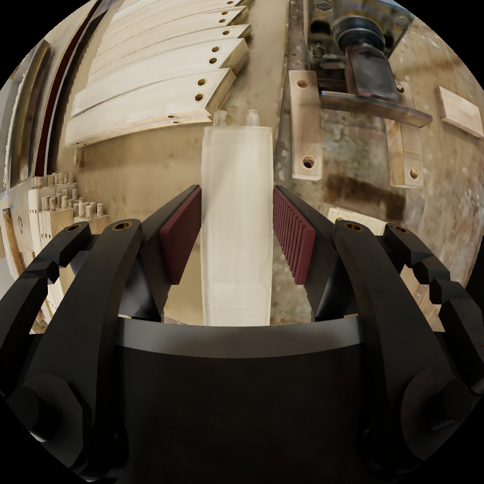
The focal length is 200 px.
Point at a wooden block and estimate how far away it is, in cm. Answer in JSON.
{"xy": [309, 150], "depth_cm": 14.5}
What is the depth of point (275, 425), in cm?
1.3
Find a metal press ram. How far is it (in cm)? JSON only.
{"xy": [366, 74], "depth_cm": 8.8}
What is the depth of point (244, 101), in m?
0.17
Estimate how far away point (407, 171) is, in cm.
12.6
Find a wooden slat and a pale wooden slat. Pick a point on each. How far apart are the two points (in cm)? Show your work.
Wooden slat: at (99, 123), depth ~ 17.5 cm
Pale wooden slat: at (245, 254), depth ~ 11.5 cm
Difference in the image plane ~ 24.9 cm
Depth difference = 17.5 - 11.5 = 6.0 cm
Distance = sqrt(difference in the image plane**2 + depth difference**2) = sqrt(24.9**2 + 6.0**2) = 25.6 cm
